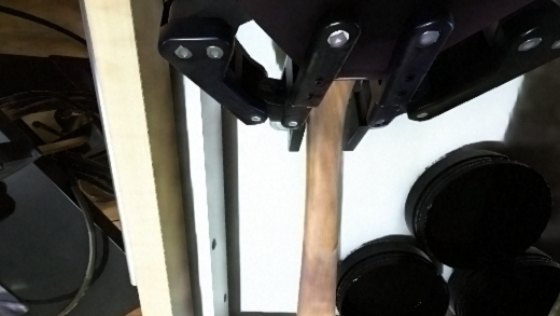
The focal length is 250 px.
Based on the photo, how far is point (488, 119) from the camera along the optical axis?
0.20 m

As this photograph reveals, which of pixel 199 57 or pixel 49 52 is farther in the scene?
pixel 49 52

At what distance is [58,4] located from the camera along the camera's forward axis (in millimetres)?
790

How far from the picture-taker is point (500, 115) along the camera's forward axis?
0.20m

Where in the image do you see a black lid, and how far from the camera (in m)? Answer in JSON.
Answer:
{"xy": [511, 196], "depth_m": 0.217}

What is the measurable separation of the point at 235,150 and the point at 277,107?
91 mm

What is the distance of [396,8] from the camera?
7.0cm

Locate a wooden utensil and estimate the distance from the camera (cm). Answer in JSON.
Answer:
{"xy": [326, 121], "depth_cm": 14.3}

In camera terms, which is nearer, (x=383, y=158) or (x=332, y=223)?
(x=332, y=223)

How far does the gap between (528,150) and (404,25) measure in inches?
8.33

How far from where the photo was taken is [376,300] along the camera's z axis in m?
0.25

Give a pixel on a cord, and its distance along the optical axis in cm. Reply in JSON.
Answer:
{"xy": [88, 274], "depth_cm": 20.4}

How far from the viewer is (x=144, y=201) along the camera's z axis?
122 mm

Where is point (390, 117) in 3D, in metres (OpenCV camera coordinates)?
(0.052, -0.019, 0.122)

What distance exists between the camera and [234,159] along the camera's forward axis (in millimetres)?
205

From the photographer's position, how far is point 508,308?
257 mm

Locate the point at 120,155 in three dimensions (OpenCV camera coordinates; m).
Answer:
(-0.075, -0.001, 0.115)

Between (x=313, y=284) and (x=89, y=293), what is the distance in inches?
8.55

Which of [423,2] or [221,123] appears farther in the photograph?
[221,123]

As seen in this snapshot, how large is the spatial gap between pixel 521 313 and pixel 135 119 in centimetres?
37.7
